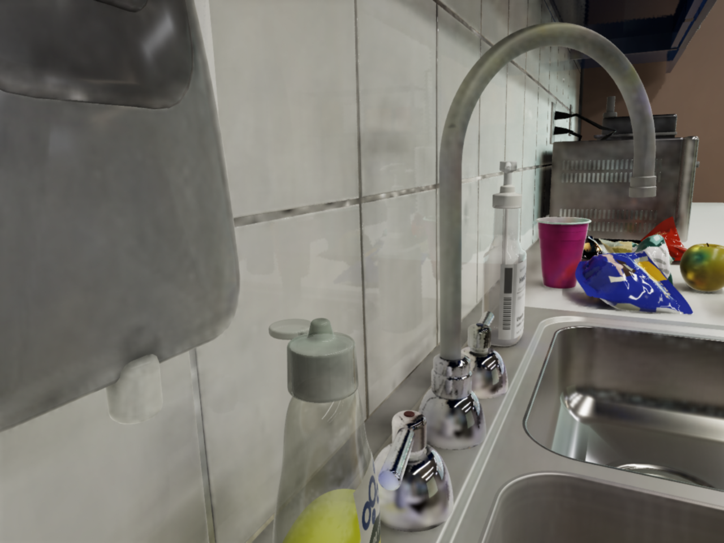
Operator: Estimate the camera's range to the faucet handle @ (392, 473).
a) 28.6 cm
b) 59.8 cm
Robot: a)
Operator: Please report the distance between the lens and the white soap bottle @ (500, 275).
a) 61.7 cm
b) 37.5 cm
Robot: a)
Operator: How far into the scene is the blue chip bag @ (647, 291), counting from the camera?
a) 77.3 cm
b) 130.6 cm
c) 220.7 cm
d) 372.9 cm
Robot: a)
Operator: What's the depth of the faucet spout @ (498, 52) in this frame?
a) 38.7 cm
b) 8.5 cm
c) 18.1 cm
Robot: a)
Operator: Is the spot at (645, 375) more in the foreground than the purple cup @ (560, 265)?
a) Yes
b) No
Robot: a)
